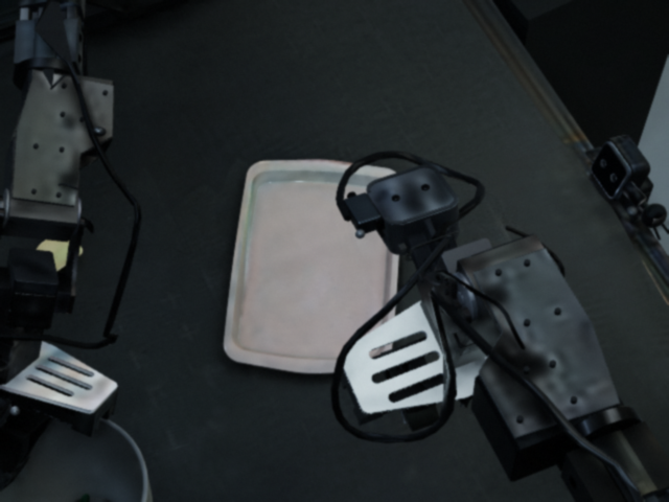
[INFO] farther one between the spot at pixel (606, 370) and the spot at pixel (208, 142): the spot at pixel (208, 142)
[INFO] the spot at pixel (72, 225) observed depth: 85 centimetres
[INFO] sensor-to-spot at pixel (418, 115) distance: 128 centimetres
